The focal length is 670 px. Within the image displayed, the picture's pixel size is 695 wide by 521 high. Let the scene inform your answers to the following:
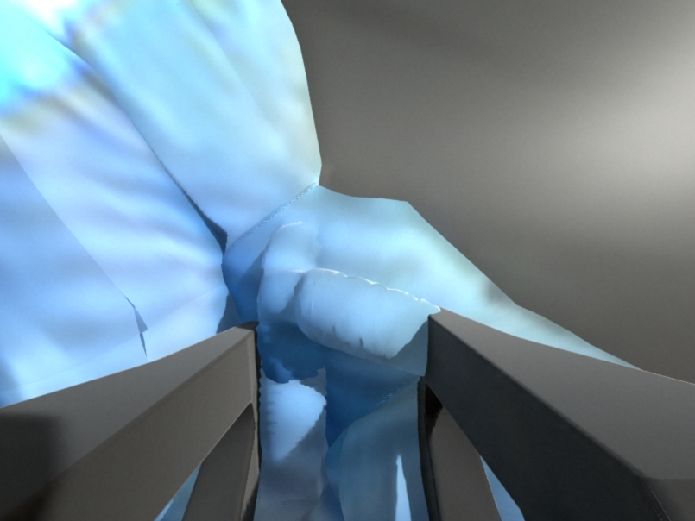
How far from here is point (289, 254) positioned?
0.10 m

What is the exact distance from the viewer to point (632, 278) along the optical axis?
163 millimetres

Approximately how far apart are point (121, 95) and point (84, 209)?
2.9 cm

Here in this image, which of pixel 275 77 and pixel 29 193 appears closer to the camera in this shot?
pixel 29 193

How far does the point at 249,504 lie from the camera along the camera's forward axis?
0.305ft

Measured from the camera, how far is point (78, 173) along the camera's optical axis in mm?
100

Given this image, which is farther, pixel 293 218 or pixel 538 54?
pixel 538 54

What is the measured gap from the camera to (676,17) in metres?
0.17

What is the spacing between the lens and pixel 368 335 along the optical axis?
85 millimetres

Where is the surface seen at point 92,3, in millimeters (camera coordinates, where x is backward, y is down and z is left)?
(-118, -45, 45)

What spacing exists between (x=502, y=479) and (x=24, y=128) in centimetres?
8.1

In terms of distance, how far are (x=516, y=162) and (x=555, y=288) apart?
3.3cm

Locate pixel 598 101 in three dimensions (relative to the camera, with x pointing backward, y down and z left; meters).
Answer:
(-0.170, -0.041, -0.064)

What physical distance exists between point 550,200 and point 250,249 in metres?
0.09

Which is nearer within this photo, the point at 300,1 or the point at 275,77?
the point at 275,77

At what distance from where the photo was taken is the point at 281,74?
138 millimetres

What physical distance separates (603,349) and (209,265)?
0.10 metres

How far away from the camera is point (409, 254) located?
106 millimetres

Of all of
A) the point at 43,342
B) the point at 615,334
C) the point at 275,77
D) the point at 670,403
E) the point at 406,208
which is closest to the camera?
the point at 670,403

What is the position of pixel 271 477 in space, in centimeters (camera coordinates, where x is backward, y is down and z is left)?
(-9.9, 3.2, 1.1)

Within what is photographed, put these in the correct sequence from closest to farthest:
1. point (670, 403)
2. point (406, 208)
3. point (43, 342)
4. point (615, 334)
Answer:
point (670, 403) → point (43, 342) → point (406, 208) → point (615, 334)

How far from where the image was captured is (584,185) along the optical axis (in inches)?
6.54

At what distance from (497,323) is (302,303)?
40mm
